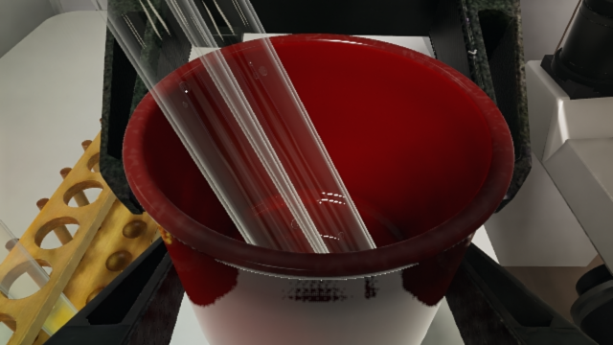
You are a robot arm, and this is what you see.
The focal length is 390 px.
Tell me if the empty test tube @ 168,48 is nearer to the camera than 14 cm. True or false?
true
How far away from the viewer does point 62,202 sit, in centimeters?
The depth is 23.0 cm.
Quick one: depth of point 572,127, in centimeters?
It's 44.7 cm away.
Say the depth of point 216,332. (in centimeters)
The depth is 9.1 cm.
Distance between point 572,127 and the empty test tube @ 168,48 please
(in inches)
About 19.6 in.
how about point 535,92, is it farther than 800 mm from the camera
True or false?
false
